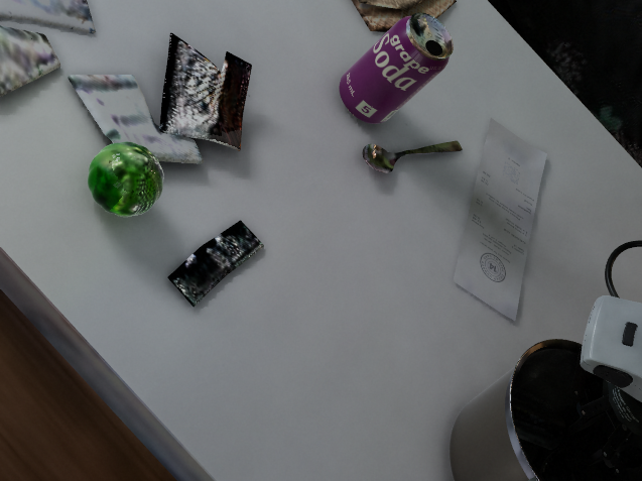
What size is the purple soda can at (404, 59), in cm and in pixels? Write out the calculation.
True span ≈ 13.0 cm
Edges: (350, 112), (442, 24)
Span in pixels = √((442 − 350)² + (112 − 24)²) = 127 px
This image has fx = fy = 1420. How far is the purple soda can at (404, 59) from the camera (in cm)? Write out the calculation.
Distance from the camera = focal length × true span / span in pixels = 1420 × 13.0 / 127 = 145.4 cm
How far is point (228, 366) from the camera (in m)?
1.187
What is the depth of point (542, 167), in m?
1.586
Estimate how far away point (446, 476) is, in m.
1.262
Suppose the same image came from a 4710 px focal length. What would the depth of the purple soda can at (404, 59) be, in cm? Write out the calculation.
Distance from the camera = focal length × true span / span in pixels = 4710 × 13.0 / 127 = 482.1 cm
